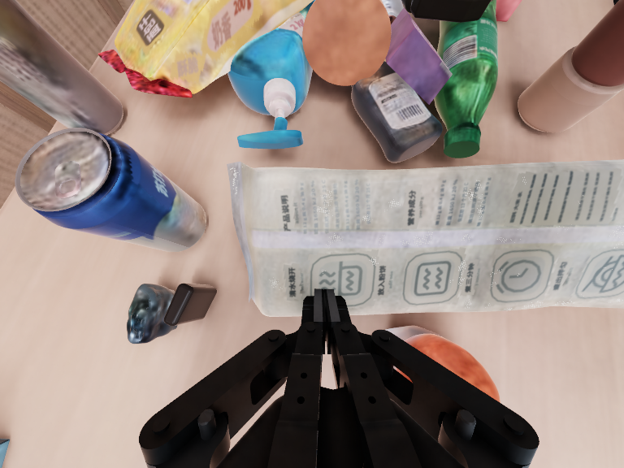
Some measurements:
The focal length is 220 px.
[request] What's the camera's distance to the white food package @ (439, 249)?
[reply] roughly 5.7 in
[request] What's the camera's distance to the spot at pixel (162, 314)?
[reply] roughly 7.5 in
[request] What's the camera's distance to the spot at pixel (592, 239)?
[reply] roughly 5.5 in
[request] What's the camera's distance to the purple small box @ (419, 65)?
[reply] roughly 8.7 in
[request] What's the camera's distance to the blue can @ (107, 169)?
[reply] roughly 5.1 in
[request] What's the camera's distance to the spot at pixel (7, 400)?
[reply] roughly 7.9 in
